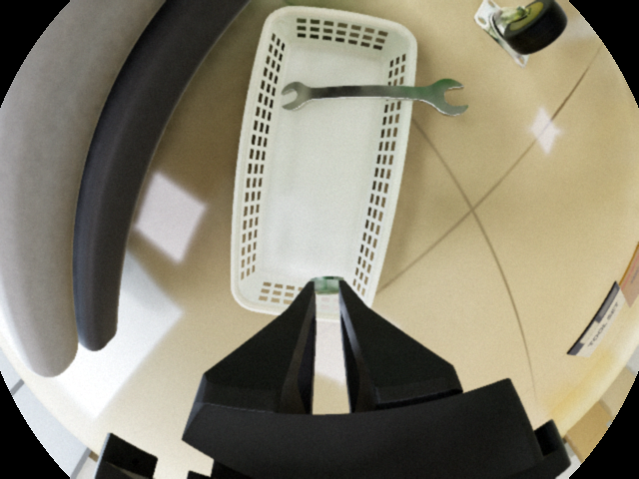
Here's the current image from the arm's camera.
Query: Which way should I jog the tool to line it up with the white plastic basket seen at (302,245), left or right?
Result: Left.
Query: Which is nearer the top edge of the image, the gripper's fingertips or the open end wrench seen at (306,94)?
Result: The open end wrench seen at (306,94).
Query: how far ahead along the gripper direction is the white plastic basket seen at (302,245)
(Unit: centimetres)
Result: 12.1 cm.
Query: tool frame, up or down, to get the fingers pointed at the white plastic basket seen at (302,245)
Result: Down.
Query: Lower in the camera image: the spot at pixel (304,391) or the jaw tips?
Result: The spot at pixel (304,391).
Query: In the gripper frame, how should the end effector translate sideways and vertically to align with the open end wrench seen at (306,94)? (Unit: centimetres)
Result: 1.6 cm to the left / 10.3 cm up.
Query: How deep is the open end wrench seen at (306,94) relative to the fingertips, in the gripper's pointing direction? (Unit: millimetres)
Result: 133 mm.
